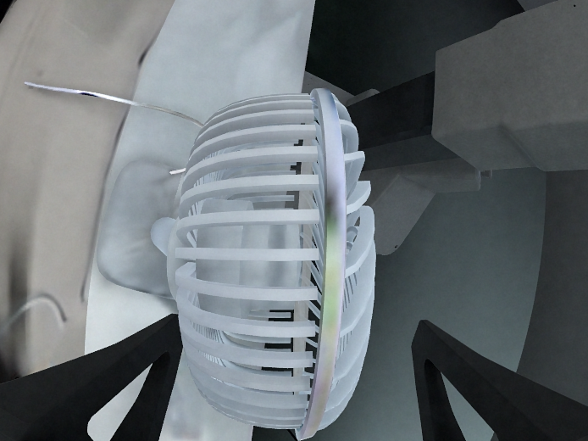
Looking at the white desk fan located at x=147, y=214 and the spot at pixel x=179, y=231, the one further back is the white desk fan located at x=147, y=214.
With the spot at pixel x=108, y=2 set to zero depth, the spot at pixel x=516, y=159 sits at 17 cm.
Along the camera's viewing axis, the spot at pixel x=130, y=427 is 8 cm out.
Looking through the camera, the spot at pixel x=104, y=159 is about 23 cm away.
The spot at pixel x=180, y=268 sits 11 cm from the camera.
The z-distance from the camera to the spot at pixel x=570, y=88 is 23 cm.
